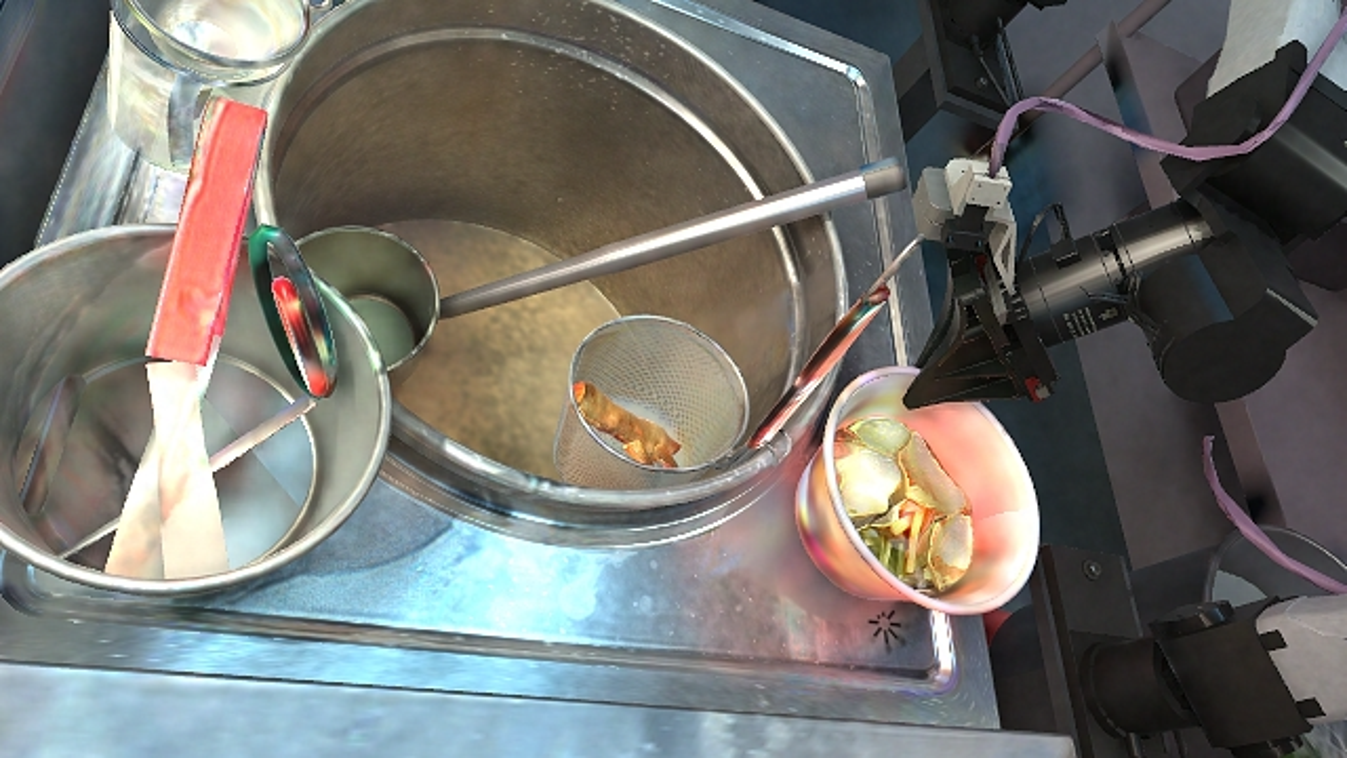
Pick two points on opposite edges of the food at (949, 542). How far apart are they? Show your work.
Physical span ≈ 4.7 cm
Endpoints: (949, 516), (949, 587)
Span in the image = 587 - 516 = 71 px
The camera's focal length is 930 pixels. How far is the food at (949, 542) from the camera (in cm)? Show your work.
Distance = focal length × physical span / span in the image = 930 × 4.7 / 71 = 61.6 cm
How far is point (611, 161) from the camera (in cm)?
85.9
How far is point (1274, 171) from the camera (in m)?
0.481
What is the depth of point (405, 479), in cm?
53.1
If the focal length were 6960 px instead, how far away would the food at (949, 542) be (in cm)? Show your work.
Distance = focal length × physical span / span in the image = 6960 × 4.7 / 71 = 460.7 cm
